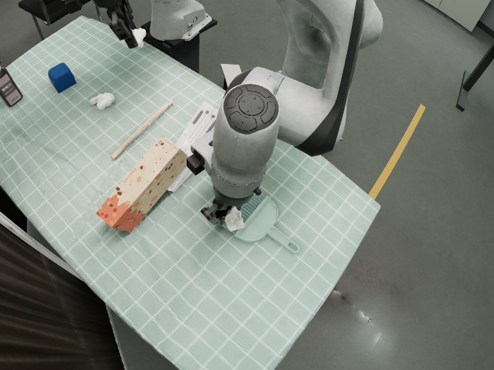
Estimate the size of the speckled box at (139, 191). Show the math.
True size ≈ 20.5 cm
Endpoints: (110, 226), (177, 146)
Size in the image = √((177 − 110)² + (226 − 146)²) = 104 px
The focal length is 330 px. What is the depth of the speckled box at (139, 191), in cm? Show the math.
Depth = focal length × true size ÷ size in the image = 330 × 20.5 ÷ 104 = 65.0 cm
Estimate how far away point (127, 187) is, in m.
0.645
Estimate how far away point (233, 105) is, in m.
0.394
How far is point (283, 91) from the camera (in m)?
0.448
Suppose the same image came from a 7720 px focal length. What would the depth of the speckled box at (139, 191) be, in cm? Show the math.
Depth = focal length × true size ÷ size in the image = 7720 × 20.5 ÷ 104 = 1521.7 cm
